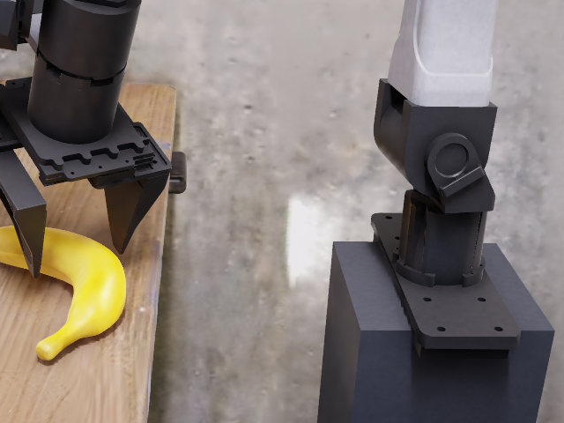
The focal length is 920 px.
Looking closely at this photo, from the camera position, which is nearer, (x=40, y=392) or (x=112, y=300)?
(x=40, y=392)

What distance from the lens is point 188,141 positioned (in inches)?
46.22

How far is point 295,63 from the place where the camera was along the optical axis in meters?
1.142

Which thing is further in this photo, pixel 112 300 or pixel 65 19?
pixel 112 300

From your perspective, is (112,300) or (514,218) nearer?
(112,300)

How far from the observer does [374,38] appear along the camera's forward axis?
1.135 metres

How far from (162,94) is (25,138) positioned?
0.515 meters

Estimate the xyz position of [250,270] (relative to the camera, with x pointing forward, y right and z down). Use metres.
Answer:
(1.252, -0.043, 0.081)

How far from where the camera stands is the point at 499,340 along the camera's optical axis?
0.620m

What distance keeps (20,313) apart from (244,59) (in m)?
0.581

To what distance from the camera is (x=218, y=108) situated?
1159 millimetres

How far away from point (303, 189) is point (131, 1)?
0.672 m

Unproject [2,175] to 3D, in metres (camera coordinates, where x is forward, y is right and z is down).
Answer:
(0.597, -0.182, -0.023)

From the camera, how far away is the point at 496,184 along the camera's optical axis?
1223mm

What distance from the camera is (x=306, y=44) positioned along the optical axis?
1133 mm

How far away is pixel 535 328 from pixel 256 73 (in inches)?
23.17

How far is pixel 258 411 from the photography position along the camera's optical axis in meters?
1.344
